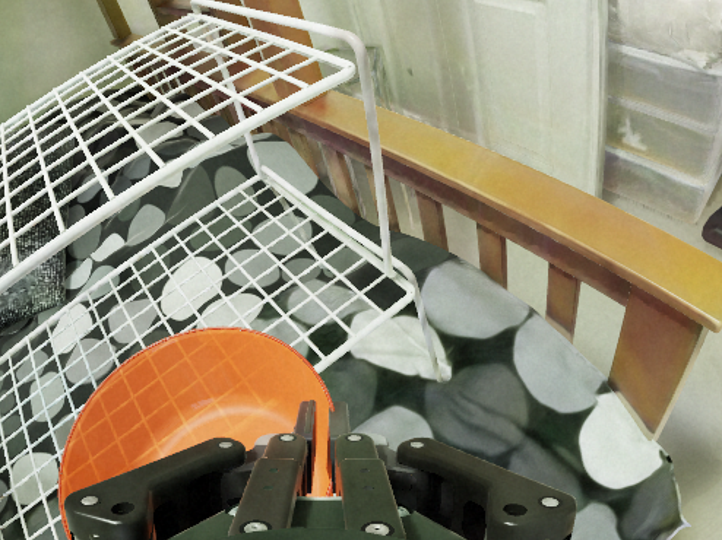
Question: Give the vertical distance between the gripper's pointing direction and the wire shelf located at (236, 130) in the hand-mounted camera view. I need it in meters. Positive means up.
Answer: 0.121

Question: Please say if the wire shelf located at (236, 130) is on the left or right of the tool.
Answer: left

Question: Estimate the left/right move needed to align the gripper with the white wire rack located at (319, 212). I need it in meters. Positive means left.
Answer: 0.008

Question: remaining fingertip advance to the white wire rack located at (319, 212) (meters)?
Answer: 0.268

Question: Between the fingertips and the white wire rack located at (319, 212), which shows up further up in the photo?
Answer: the white wire rack located at (319, 212)

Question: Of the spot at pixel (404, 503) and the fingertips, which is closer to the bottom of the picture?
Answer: the spot at pixel (404, 503)

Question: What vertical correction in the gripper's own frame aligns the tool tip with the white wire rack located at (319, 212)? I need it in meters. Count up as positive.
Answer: 0.084

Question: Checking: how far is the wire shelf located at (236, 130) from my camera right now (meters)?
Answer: 0.239

